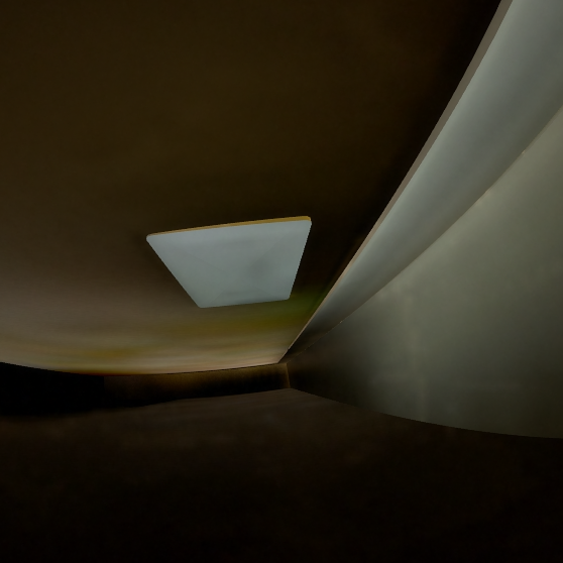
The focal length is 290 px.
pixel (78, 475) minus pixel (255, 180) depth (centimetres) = 2.3
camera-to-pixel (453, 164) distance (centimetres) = 8.8
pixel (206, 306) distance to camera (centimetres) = 22.0
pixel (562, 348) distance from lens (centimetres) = 7.1
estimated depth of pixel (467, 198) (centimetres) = 11.1
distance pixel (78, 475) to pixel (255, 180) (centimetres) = 18.3
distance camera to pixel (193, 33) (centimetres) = 4.1
